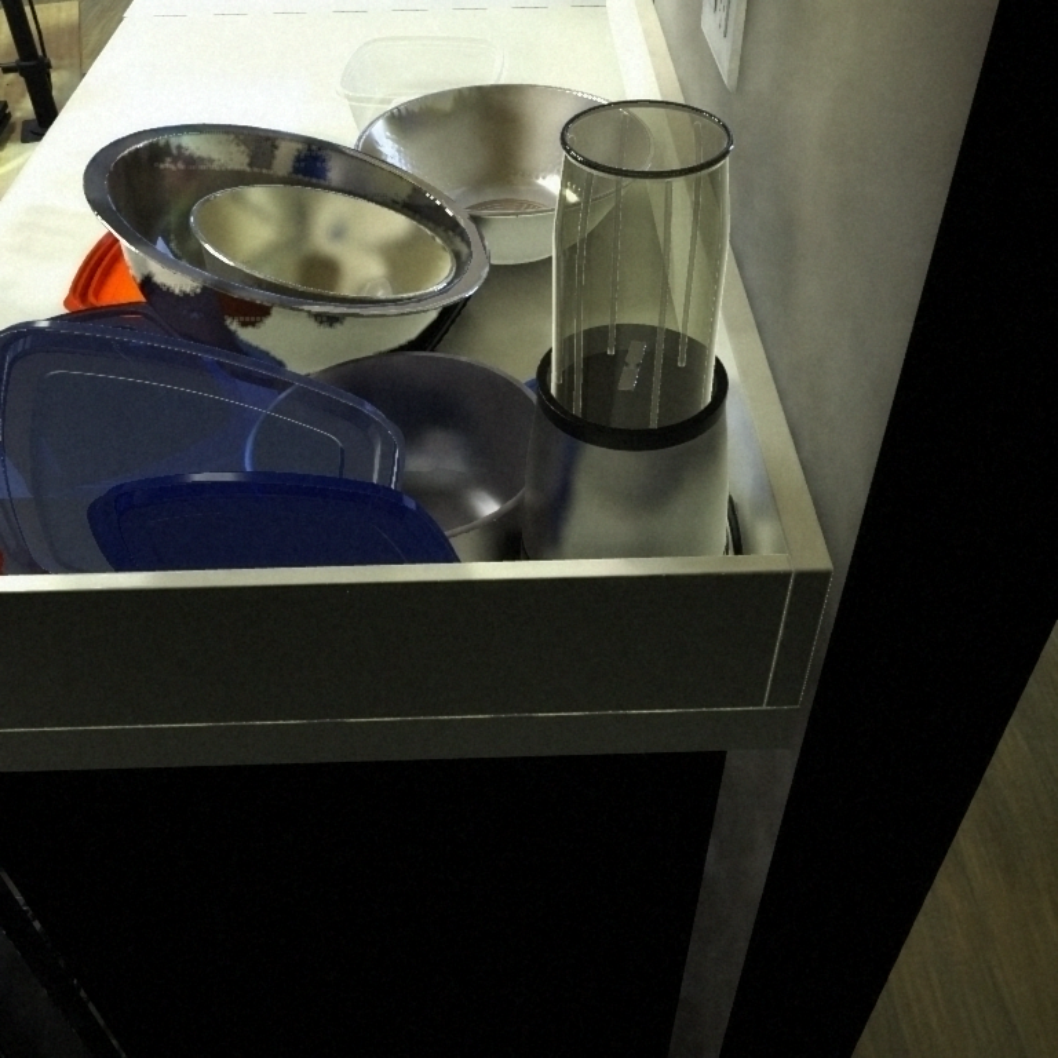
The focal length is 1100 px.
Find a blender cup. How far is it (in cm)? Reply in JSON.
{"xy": [631, 178], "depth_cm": 45.0}
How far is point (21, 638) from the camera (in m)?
0.562
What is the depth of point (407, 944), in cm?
97.2
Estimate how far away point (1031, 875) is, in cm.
153.6
